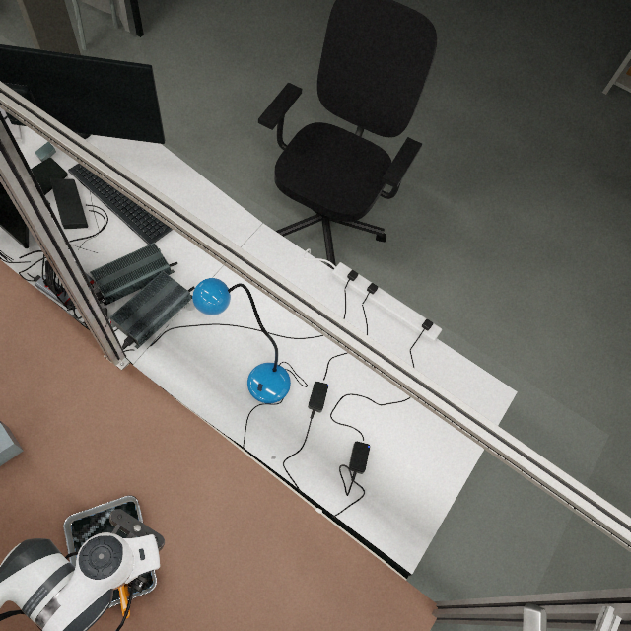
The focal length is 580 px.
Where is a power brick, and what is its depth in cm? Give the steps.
Position in the image: (316, 395)
Endpoints: (314, 410), (321, 382)
Span in the image = √((321 - 314)² + (410 - 382)²) = 29 px
Actual span ≈ 9.2 cm
Depth = focal length × actual span / span in the image = 580 × 9.2 / 29 = 184.0 cm
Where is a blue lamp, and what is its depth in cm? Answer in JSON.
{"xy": [272, 382], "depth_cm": 184.2}
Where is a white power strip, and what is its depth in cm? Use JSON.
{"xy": [414, 321], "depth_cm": 199.6}
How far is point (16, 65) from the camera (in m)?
1.829
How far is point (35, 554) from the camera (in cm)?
97.0
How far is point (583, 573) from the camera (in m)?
2.396
